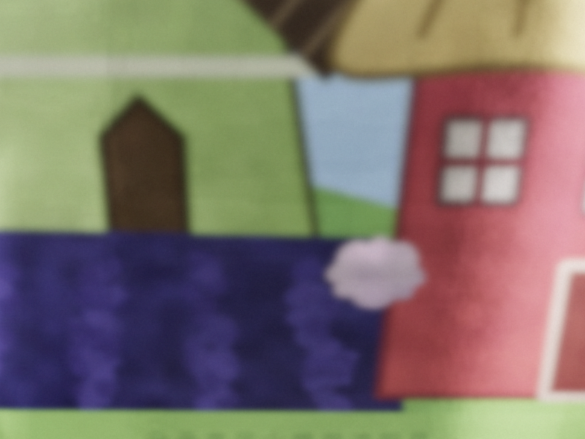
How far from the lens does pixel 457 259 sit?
7.4cm

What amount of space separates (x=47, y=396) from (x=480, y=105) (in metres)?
0.057

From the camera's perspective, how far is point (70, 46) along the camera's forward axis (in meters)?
0.066

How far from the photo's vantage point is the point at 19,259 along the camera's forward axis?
7.4cm

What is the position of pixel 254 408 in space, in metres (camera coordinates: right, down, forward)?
(-0.004, 0.022, 0.082)

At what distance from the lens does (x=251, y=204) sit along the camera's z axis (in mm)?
72

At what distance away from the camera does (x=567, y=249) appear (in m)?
0.074

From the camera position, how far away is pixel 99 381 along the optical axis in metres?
0.080

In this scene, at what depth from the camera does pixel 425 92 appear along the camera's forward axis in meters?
0.068

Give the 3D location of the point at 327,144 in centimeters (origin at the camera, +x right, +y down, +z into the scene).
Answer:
(0.3, -0.7, 7.0)

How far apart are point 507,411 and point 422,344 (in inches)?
0.54

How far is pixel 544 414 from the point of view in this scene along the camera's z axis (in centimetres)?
8.2

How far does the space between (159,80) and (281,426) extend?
42 millimetres

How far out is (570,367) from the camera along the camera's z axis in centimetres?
8.0

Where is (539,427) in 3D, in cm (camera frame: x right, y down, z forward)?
(2.9, 2.4, 8.3)

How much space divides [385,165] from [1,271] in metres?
0.042
